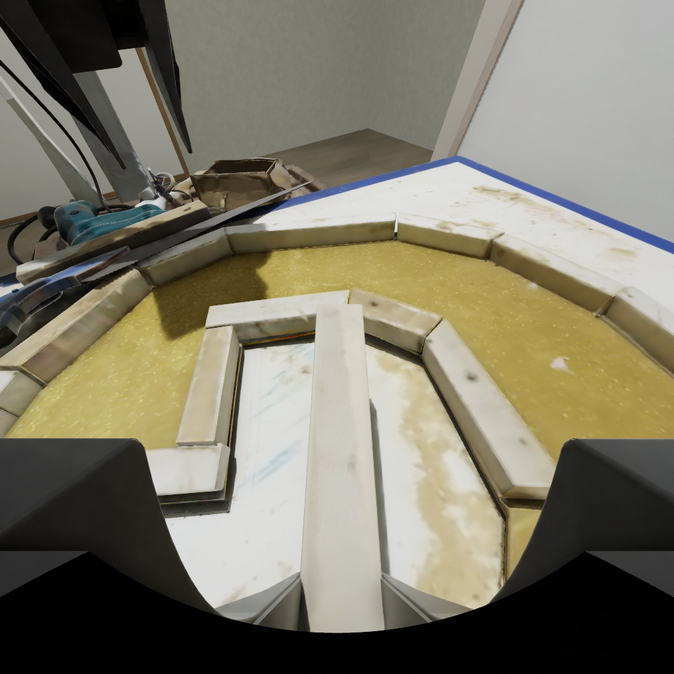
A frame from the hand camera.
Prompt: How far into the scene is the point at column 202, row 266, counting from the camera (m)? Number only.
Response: 0.362

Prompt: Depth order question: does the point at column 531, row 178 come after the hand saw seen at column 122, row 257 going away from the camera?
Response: Yes.

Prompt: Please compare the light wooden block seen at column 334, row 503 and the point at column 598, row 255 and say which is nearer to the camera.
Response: light wooden block seen at column 334, row 503

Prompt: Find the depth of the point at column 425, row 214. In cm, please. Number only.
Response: 43.5

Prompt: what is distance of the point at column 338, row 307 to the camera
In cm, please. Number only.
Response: 17.0

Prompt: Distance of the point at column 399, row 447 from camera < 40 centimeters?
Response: Yes.

